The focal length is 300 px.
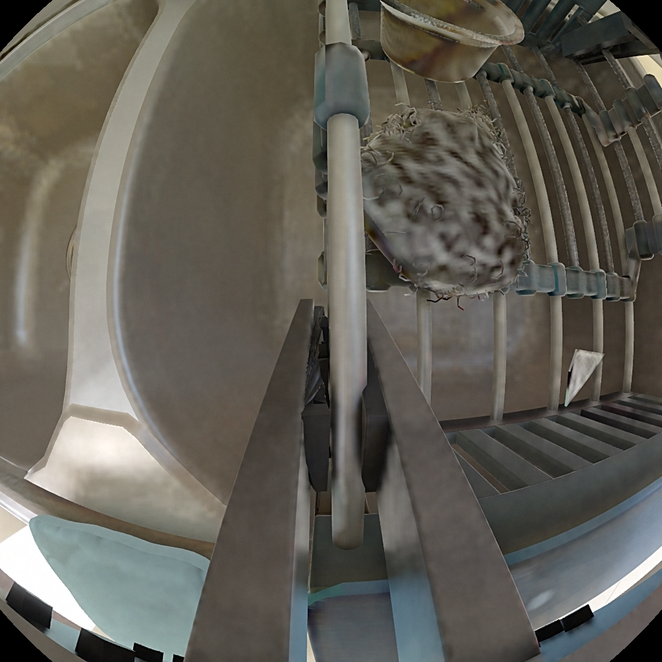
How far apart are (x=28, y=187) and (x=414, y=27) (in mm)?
497

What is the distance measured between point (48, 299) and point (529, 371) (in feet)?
1.860

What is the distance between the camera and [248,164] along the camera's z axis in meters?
0.209

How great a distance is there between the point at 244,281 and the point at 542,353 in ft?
0.920

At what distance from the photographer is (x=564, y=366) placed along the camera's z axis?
0.676ft

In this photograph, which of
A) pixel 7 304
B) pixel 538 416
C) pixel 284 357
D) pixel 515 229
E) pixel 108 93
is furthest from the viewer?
pixel 7 304

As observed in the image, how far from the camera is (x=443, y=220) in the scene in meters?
0.083

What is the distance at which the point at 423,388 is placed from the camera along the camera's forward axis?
0.113 meters

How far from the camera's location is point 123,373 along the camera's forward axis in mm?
86

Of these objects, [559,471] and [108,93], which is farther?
[108,93]

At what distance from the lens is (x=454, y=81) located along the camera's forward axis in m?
0.106

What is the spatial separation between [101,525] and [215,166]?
0.652 ft

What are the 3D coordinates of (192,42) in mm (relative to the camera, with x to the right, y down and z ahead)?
(-76, -159, 96)

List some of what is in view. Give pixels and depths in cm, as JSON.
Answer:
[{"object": "drain rack", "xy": [605, 481], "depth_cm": 4.7}, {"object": "white scrap", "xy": [586, 368], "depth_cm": 11.2}, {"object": "steel wool ball", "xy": [460, 229], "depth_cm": 8.4}]

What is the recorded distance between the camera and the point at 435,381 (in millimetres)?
256

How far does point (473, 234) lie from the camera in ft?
0.278

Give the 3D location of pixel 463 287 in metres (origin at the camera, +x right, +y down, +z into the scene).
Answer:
(0.047, -0.015, 0.097)

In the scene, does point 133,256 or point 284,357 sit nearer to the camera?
point 284,357
